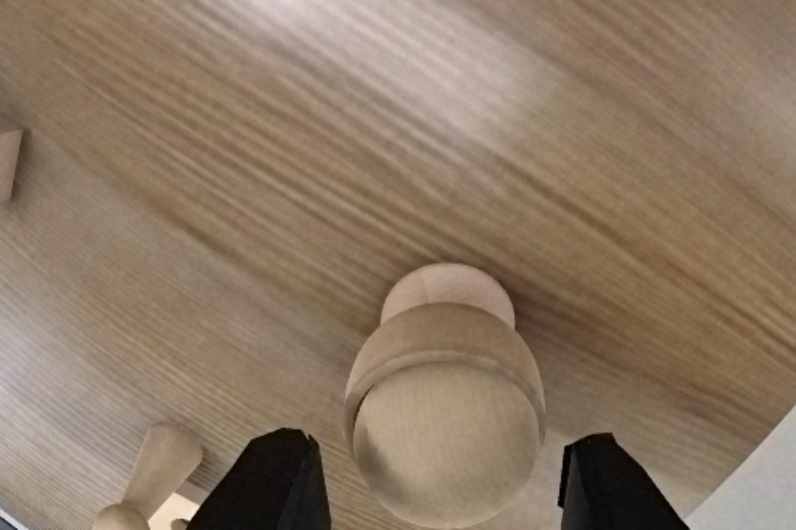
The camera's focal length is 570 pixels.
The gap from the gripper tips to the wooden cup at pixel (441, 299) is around 63 millimetres.
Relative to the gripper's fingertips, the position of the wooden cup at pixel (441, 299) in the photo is higher.
